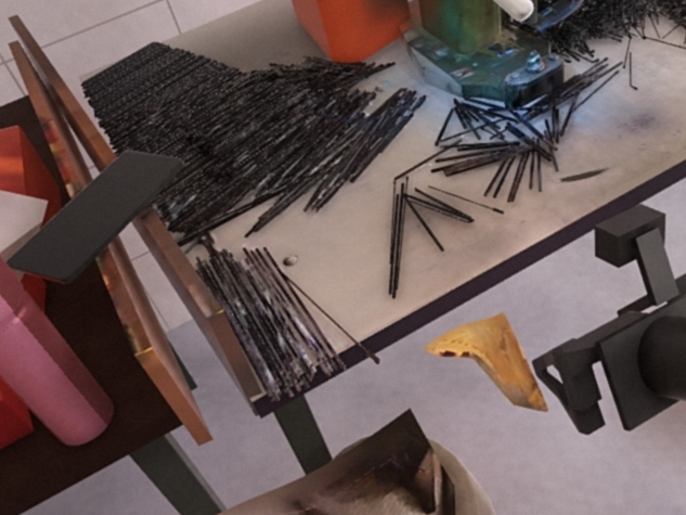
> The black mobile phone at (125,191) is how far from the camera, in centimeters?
About 73.8 cm
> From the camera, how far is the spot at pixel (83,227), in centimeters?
About 71.5 cm
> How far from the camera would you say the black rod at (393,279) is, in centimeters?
About 74.9 cm
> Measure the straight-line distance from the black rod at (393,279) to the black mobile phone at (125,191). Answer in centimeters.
About 28.5 cm
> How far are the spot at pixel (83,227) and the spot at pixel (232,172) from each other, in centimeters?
About 24.9 cm
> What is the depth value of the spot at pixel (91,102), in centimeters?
About 112.8 cm
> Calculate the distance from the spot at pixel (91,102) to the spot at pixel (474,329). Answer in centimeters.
About 71.2 cm
